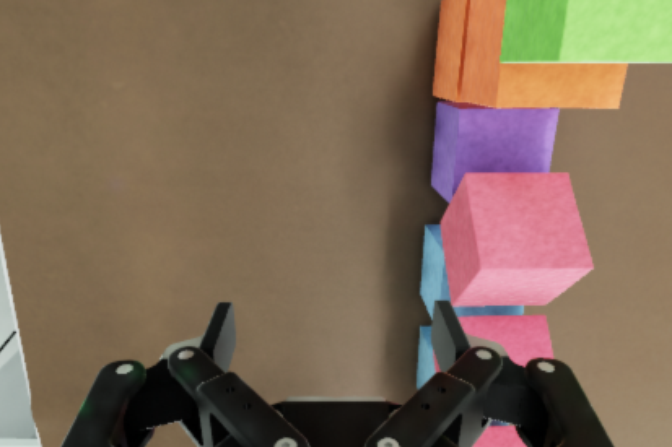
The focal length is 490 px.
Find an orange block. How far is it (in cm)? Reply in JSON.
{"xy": [501, 80], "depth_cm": 23.6}
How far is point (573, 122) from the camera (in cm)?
36.5
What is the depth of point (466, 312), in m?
0.35
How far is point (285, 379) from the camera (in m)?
0.44
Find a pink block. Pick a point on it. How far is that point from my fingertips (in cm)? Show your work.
Where the fingertips would meet: pixel (333, 305), depth ≈ 22.1 cm
Pink block: pixel (541, 252), depth ≈ 26.6 cm
Ahead = object depth - fingertip depth = 26.6 - 22.1 = 4.5 cm
Right of the fingertips ≈ 11.3 cm
Down from the fingertips ≈ -2.4 cm
Total distance = √(ahead² + right² + down²) = √(4.5² + 11.3² + (-2.4)²) = 12.4 cm
